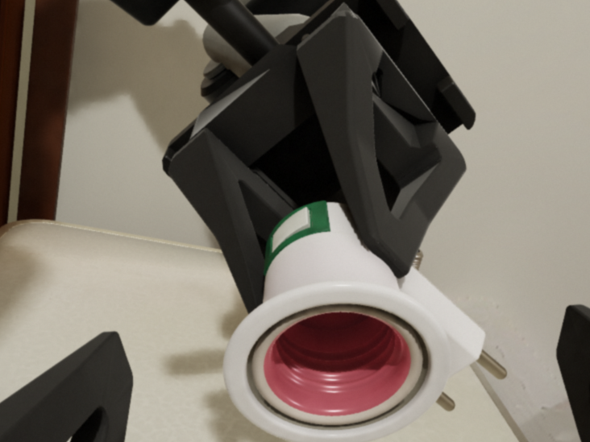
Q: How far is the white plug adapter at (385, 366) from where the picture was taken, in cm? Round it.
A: 13 centimetres
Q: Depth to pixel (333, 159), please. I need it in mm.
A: 147 millimetres
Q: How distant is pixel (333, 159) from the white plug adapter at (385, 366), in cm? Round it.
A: 5 centimetres
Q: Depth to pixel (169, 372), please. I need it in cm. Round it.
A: 55 centimetres
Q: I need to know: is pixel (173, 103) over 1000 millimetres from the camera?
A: No
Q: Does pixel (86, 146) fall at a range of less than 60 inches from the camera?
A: Yes
